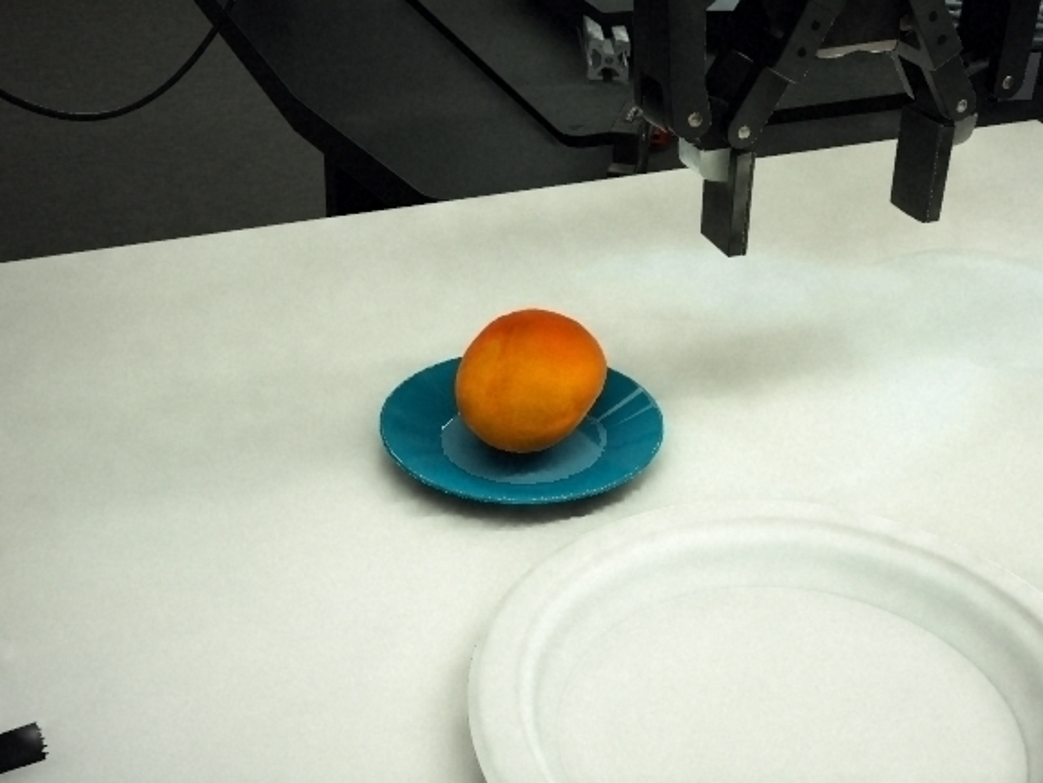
Q: gripper aperture needed for the orange toy fruit at pixel (542, 381)? Give it in cm. Leave out the unit.
A: 5.1
Q: At what distance from the camera does the orange toy fruit at pixel (542, 381) appear? Give it in cm. Leave out the unit.
A: 50.9
